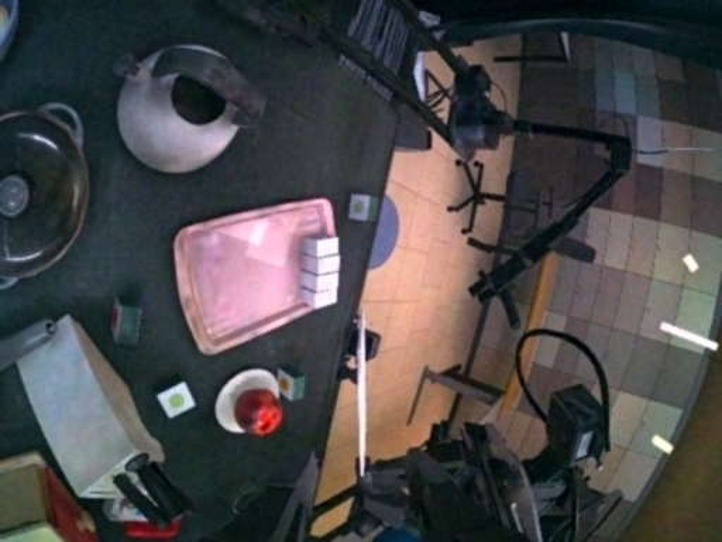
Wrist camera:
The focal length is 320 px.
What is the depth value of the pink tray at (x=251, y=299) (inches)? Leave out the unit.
14.9
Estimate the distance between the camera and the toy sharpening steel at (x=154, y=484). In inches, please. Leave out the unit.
6.4
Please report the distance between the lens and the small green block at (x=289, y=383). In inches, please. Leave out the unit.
16.4
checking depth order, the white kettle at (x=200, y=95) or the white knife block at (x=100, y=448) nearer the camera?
white knife block
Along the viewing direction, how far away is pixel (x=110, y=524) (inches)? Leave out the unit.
9.7
